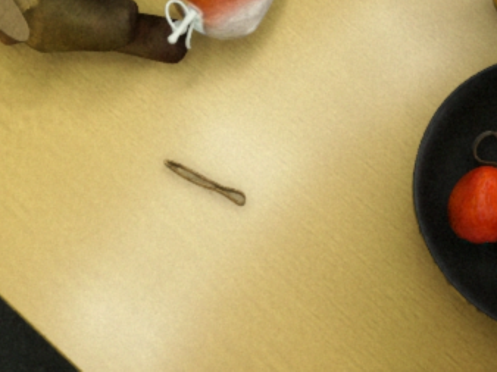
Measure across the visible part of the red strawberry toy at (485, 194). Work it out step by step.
Actual span ≈ 4.7 cm
Opposite edges: (485, 166), (485, 245)
Apparent span = 245 - 166 = 79 px
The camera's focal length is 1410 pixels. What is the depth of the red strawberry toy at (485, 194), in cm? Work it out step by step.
Distance = focal length · actual span / apparent span = 1410 · 4.7 / 79 = 83.9 cm
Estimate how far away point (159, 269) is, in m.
0.869
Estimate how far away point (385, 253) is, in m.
0.860
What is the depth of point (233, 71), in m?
0.908
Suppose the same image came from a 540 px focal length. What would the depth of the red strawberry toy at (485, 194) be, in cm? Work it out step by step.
Distance = focal length · actual span / apparent span = 540 · 4.7 / 79 = 32.1 cm
